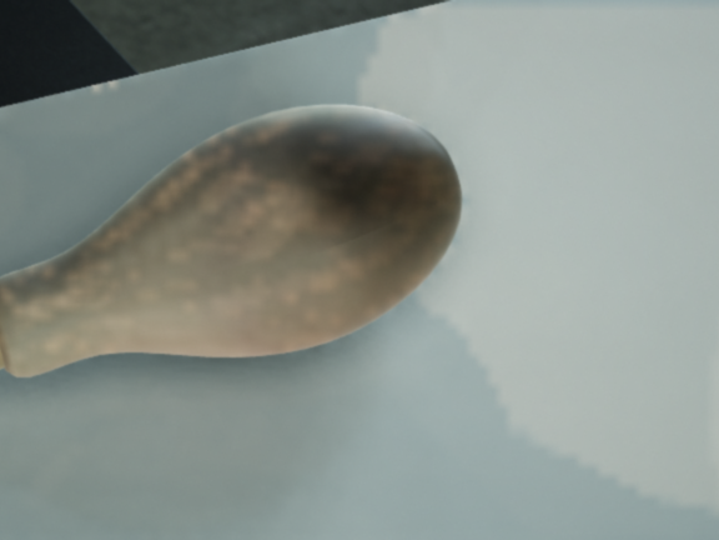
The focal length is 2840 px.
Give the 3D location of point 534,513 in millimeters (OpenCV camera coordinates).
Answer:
(28, 39, 456)

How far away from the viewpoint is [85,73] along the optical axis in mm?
1477

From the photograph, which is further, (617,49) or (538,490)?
(617,49)

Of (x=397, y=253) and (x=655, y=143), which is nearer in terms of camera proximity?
(x=397, y=253)

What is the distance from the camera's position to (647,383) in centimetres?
47.5

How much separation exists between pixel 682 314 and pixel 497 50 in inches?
2.50

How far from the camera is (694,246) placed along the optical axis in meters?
0.493

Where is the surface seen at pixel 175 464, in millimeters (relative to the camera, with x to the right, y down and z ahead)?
(-29, 31, 453)

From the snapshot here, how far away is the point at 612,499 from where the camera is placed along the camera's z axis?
460 mm

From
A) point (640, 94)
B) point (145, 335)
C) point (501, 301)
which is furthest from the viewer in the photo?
point (640, 94)

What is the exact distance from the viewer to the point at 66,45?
148.6 cm

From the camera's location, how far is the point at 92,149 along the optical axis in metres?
0.489

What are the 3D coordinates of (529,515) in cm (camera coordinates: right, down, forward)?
(2.7, 3.9, 45.6)

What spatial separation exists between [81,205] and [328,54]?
0.057 metres

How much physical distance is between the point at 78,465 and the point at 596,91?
12.4 cm

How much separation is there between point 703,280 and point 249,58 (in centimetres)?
9.0

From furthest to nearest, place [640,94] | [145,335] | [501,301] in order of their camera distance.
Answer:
[640,94], [501,301], [145,335]

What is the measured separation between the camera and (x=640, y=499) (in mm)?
461

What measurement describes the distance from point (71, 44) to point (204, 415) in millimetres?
1045

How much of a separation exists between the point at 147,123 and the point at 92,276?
5.6 centimetres

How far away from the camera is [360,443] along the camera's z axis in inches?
18.11

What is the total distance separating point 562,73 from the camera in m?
0.513

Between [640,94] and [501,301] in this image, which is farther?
[640,94]
